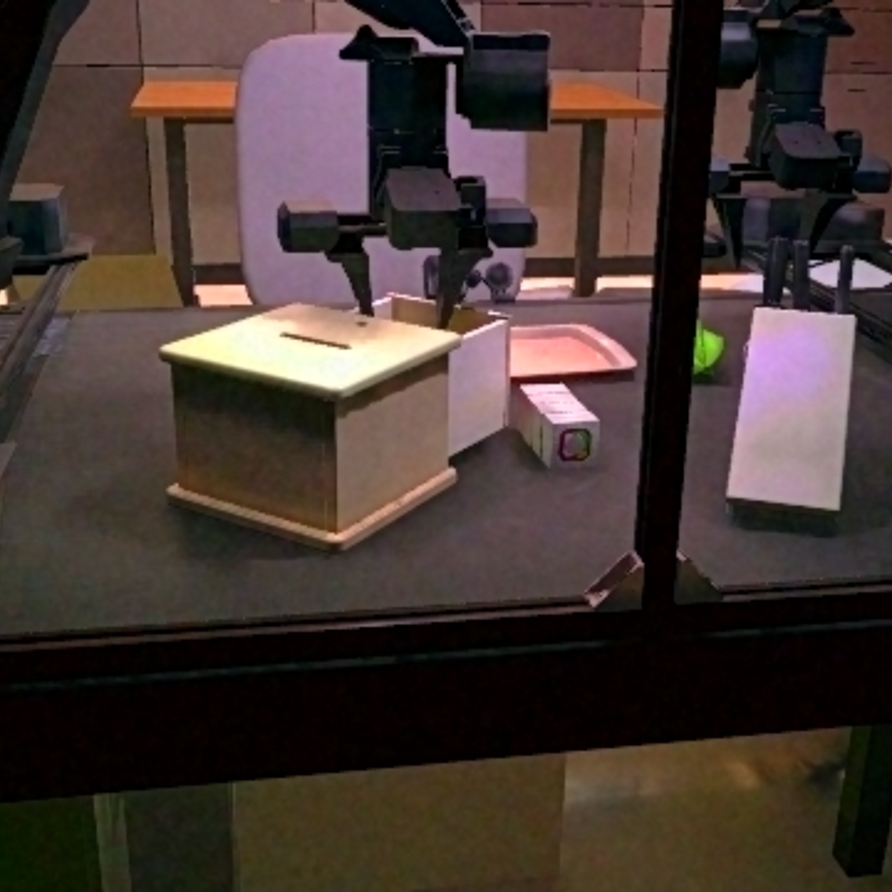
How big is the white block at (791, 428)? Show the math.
True span ≈ 14.5 cm
Endpoints: (780, 519), (806, 312)
Span in the image = √((806 − 780)² + (519 − 312)²) = 209 px
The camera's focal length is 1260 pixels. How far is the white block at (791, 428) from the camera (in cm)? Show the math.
Distance = focal length × true span / span in the image = 1260 × 14.5 / 209 = 87.4 cm
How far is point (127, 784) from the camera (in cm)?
71.8
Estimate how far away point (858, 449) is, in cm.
100.6
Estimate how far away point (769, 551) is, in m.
0.83
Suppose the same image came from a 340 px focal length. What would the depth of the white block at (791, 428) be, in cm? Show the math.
Distance = focal length × true span / span in the image = 340 × 14.5 / 209 = 23.6 cm
